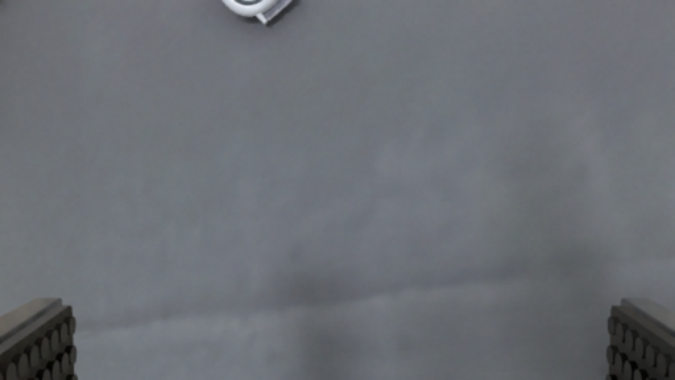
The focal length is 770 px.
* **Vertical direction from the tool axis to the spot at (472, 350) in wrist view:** Down
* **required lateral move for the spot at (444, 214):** Right
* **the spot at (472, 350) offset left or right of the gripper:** Right by 49 mm
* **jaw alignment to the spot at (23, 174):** Left by 127 mm and up by 17 mm
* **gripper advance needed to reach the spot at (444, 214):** 148 mm
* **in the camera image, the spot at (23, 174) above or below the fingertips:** Above
